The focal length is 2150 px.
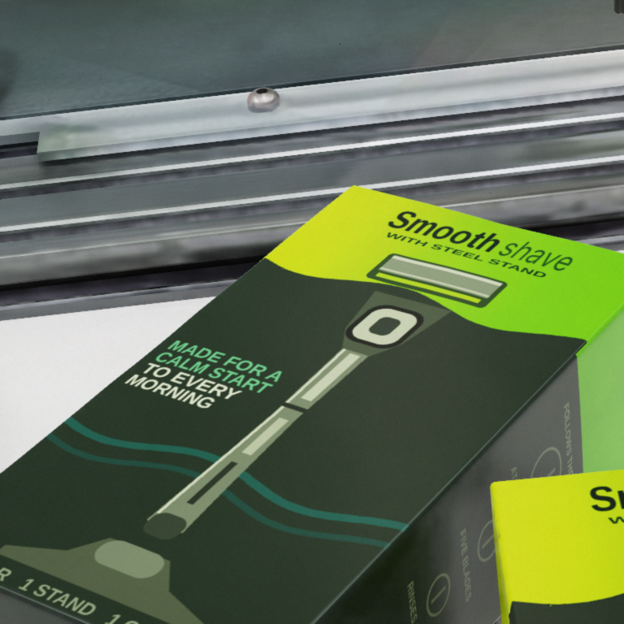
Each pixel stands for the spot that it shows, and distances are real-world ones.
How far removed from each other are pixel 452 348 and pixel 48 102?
29.6cm

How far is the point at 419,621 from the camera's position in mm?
486

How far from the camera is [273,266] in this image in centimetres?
56.8

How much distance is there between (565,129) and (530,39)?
0.181 ft

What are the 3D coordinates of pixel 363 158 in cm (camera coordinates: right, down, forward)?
(1.7, -5.2, 72.7)

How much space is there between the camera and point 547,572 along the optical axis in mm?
451

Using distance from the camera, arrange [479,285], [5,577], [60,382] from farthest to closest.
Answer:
[60,382] > [479,285] > [5,577]

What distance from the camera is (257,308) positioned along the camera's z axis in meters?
0.551

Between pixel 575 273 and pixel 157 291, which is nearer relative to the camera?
pixel 575 273

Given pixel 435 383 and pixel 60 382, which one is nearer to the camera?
pixel 435 383

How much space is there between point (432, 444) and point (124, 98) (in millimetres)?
315

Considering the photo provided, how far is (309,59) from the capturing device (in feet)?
2.577

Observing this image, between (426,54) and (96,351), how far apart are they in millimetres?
204

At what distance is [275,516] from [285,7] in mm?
384

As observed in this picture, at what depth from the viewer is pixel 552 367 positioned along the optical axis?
515mm

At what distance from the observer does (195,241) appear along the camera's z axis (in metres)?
0.698

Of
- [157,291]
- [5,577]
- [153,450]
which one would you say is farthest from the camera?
[157,291]

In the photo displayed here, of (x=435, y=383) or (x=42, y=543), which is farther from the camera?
(x=435, y=383)

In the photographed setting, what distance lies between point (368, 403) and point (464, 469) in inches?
1.38

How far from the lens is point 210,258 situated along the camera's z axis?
701mm

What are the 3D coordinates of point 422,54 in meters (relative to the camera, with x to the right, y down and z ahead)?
(0.040, -0.093, 0.779)

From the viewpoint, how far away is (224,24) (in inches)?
32.23

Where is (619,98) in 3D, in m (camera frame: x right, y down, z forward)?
(0.106, -0.074, 0.743)
